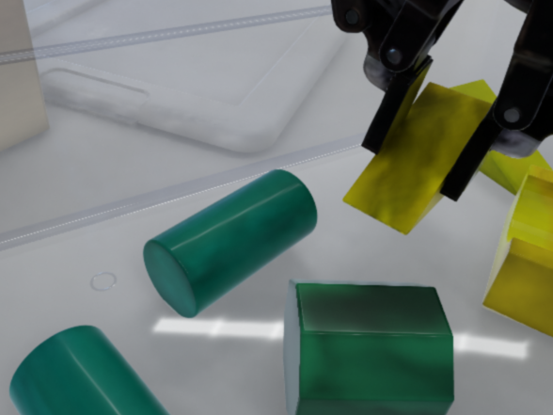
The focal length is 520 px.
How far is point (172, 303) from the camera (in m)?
0.178
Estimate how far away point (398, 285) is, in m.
0.147
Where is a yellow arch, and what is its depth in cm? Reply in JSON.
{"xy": [537, 284], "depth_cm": 17.4}
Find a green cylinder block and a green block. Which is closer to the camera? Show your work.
Green cylinder block: at (197, 253), depth ~ 16.5 cm
Green block: at (355, 372), depth ~ 13.1 cm
Depths: 13.1 < 16.5
Closer to the camera: green block
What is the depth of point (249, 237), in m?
0.176
